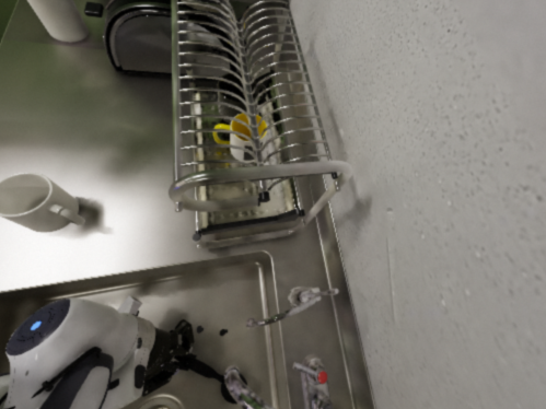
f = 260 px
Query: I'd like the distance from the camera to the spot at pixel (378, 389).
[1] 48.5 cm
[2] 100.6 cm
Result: 1
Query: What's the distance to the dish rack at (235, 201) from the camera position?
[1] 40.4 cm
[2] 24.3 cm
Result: 1
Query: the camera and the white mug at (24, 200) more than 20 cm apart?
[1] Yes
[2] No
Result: 1
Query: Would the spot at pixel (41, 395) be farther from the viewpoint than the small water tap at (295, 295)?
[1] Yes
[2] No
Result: 2
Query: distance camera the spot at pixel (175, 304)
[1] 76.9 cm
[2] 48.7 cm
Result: 1
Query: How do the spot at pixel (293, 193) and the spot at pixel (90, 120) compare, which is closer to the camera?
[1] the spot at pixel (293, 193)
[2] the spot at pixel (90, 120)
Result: 1
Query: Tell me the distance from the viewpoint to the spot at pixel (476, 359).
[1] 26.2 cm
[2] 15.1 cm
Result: 1
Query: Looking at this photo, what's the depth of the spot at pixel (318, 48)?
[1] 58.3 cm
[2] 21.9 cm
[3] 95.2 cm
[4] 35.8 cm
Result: 1
